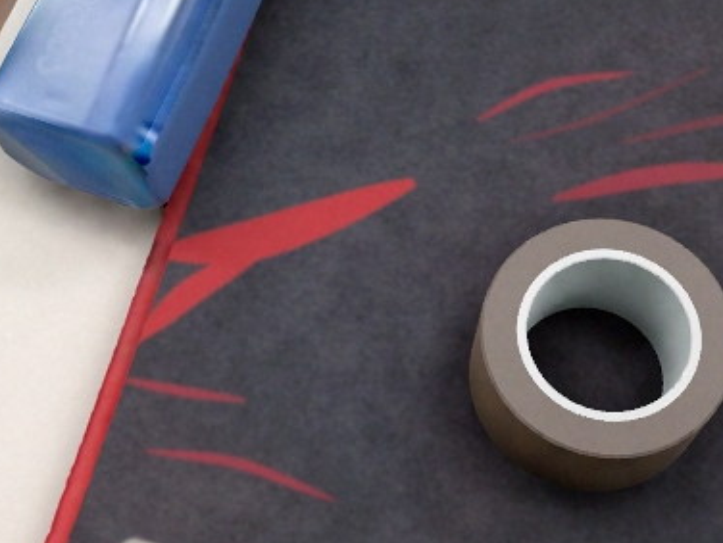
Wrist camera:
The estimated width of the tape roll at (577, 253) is 4.9 cm.
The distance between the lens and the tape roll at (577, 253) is 27.4 cm.
